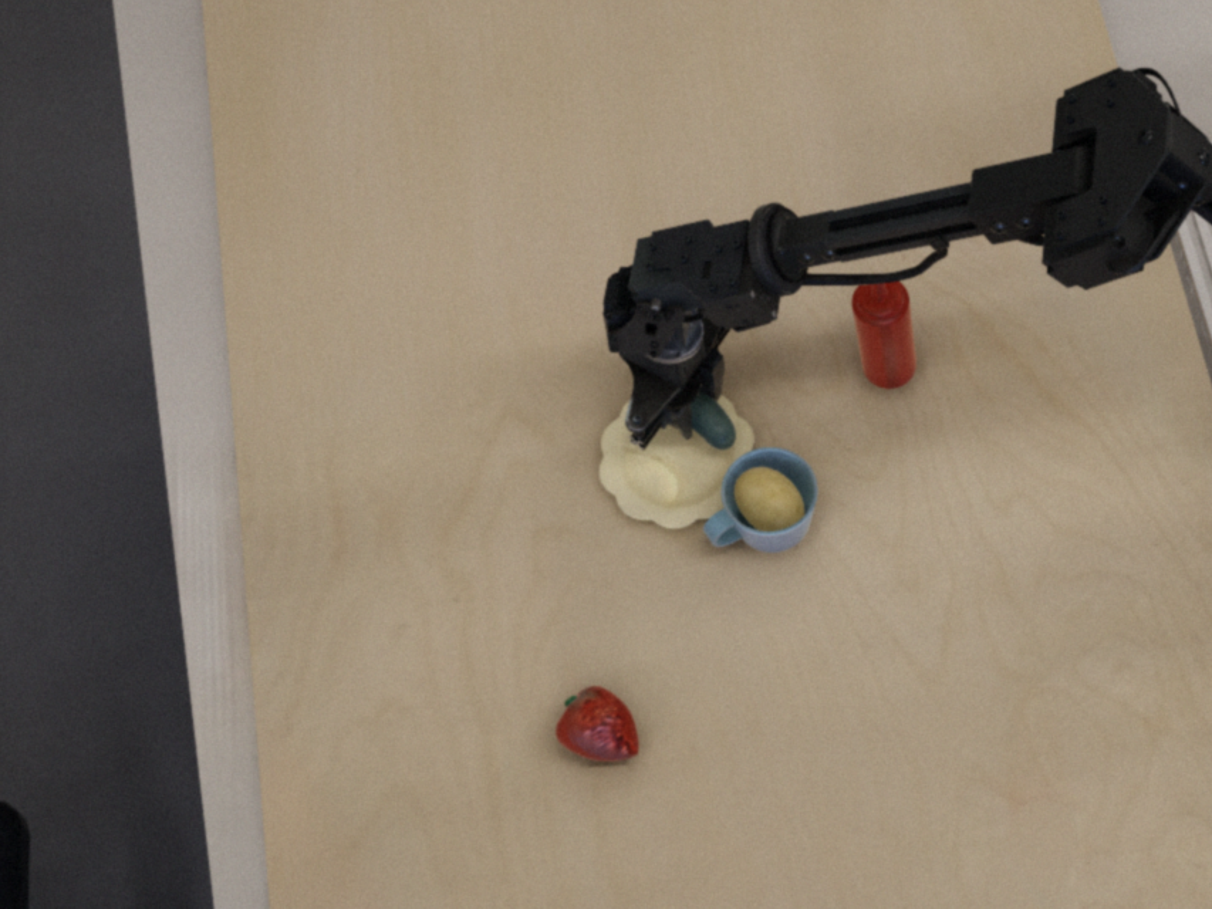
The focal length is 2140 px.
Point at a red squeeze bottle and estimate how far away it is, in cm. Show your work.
Location: (893, 313)
Endpoints: (858, 339), (913, 331)
Apparent size = √((913 - 858)² + (339 - 331)²) = 56 px
True size ≈ 3.4 cm
Distance from the camera = focal length · true size / apparent size = 2140 · 3.4 / 56 = 129.9 cm
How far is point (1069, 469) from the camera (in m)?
1.307
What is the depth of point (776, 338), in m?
1.365
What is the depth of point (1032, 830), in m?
1.201
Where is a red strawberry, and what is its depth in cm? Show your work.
Location: (601, 716)
Endpoints: (556, 723), (635, 723)
Apparent size = 635 - 556 = 79 px
True size ≈ 4.4 cm
Distance from the camera = focal length · true size / apparent size = 2140 · 4.4 / 79 = 119.2 cm
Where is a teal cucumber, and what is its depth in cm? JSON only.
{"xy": [711, 426], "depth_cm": 130.0}
